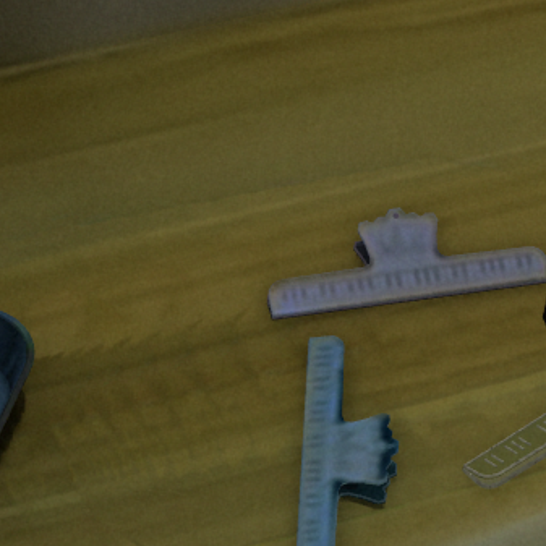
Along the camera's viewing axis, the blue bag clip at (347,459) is 1.53m out.
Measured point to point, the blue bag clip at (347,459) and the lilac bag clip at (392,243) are 0.14m apart.
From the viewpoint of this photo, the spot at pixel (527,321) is 1.61m away.
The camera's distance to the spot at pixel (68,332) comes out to 1.58m.
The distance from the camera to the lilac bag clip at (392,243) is 1.61m.
